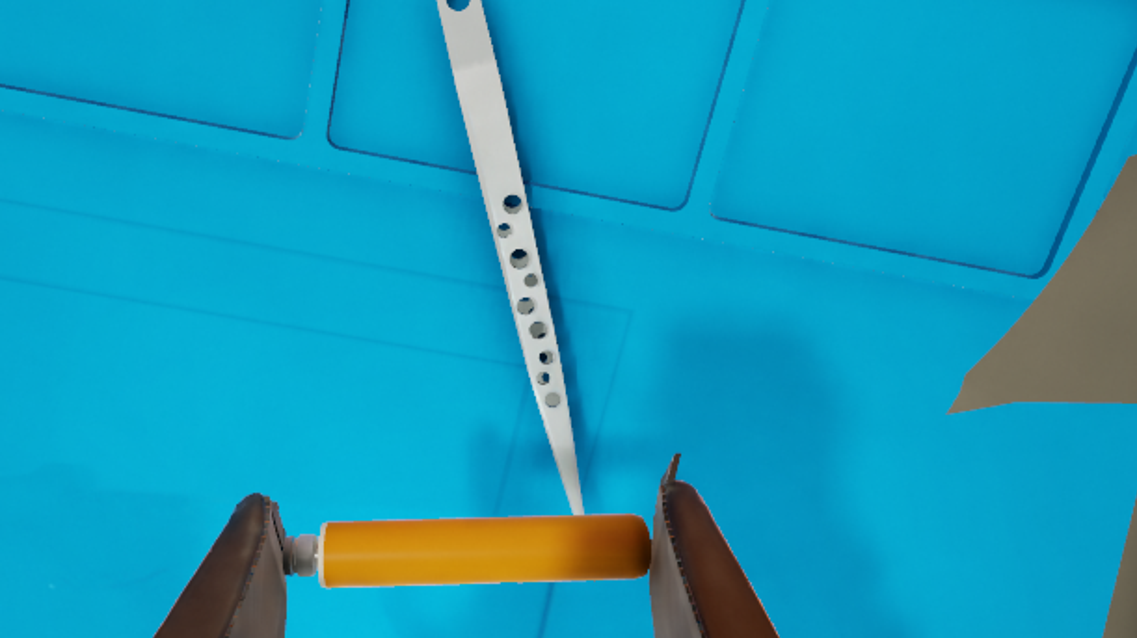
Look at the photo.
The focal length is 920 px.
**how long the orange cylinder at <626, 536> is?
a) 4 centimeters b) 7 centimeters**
a)

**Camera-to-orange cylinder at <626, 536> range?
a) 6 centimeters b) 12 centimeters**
b)

